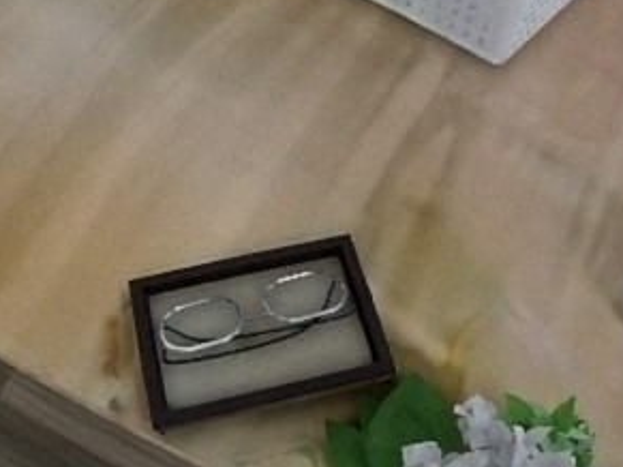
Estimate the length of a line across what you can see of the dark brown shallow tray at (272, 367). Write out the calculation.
Real size ≈ 14.8 cm
Edge pixels: (139, 358), (374, 304)
Size in the image = sqrt((374 - 139)^2 + (358 - 304)^2) = 241 px
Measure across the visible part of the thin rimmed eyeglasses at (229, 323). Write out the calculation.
Real size ≈ 11.6 cm
Edge pixels: (163, 341), (346, 292)
Size in the image = sqrt((346 - 163)^2 + (341 - 292)^2) = 189 px
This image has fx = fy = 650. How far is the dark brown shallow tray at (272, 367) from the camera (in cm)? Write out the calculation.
Depth = focal length * real size / size in the image = 650 * 14.8 / 241 = 39.9 cm
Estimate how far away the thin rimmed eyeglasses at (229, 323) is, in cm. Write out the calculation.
Depth = focal length * real size / size in the image = 650 * 11.6 / 189 = 39.9 cm
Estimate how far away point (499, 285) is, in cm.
45.0
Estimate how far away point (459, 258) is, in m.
0.456
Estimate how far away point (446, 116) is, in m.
0.516
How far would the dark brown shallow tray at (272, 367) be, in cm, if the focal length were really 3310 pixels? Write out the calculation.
Depth = focal length * real size / size in the image = 3310 * 14.8 / 241 = 203.3 cm
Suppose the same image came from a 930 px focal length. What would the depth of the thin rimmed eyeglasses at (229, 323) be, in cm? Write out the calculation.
Depth = focal length * real size / size in the image = 930 * 11.6 / 189 = 57.1 cm
